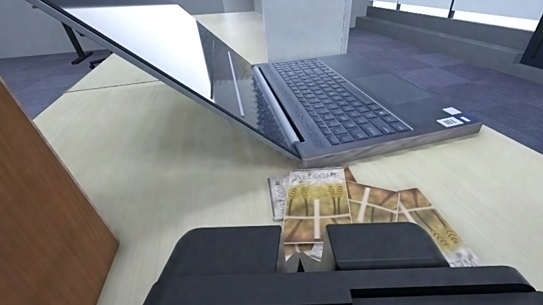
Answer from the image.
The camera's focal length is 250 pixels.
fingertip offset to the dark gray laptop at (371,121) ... 9.7 centimeters to the right, 1.9 centimeters up, 18.3 centimeters forward.
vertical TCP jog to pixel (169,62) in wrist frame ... 10.1 centimeters up.
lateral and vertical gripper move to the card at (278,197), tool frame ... 1.6 centimeters to the left, 1.3 centimeters down.
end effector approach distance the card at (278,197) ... 7.5 centimeters.
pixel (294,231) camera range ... 19.0 centimeters.
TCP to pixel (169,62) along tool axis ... 10.2 centimeters.
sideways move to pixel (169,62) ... 9.9 centimeters to the left.
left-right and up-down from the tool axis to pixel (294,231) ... 0.2 centimeters to the left, 1.4 centimeters down.
